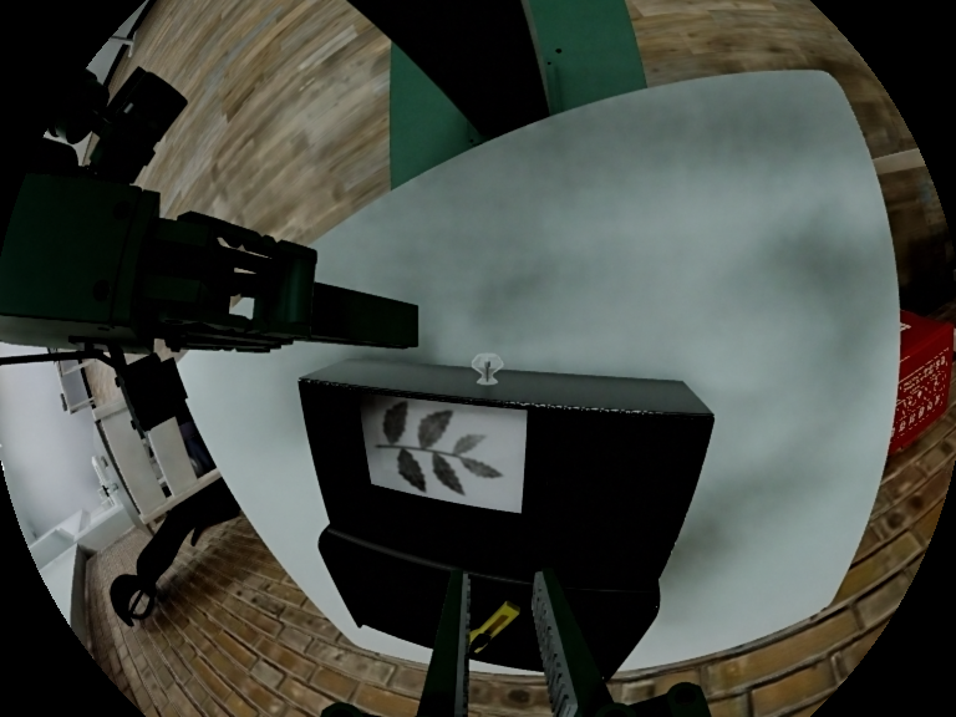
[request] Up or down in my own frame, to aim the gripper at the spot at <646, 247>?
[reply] up
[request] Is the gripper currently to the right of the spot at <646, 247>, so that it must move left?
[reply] no
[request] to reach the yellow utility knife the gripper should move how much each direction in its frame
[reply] 1.0 centimetres to the left, 12.6 centimetres down and 7.4 centimetres forward
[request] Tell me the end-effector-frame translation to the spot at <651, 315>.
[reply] 9.3 centimetres to the right, 12.0 centimetres up and 7.1 centimetres forward
